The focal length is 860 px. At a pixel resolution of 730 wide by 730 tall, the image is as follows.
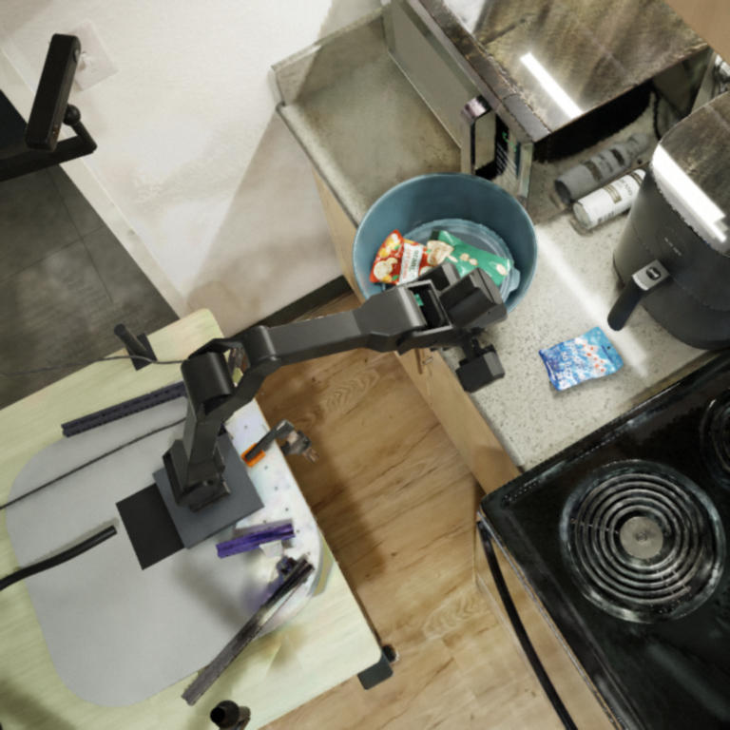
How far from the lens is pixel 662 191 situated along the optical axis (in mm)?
1180

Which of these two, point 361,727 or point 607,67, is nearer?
point 607,67

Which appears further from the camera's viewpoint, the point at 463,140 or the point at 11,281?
the point at 11,281

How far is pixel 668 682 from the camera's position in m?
1.171

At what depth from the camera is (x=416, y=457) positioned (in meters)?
2.275

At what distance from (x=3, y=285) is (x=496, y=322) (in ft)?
6.358

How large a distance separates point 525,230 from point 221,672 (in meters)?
0.839

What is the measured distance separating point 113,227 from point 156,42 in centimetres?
43.2

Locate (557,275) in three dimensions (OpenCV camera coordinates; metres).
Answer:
(0.331, -0.154, 1.469)

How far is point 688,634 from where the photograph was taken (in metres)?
1.191

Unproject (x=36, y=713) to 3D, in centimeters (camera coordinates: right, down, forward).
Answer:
(-50.5, 53.6, 131.6)

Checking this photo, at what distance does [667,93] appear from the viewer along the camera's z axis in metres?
1.331

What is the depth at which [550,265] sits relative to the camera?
1477 millimetres

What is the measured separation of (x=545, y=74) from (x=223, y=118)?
64.2 centimetres

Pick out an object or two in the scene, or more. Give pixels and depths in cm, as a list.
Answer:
- blue bowl [419, 194]: 145.3 cm
- blue snack bag [567, 370]: 139.2 cm
- white bottle [601, 207]: 145.1 cm
- air fryer basket [687, 329]: 134.0 cm

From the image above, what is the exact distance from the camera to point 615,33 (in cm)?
129.6

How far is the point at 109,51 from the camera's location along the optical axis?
4.501ft

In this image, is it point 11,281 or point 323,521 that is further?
point 11,281
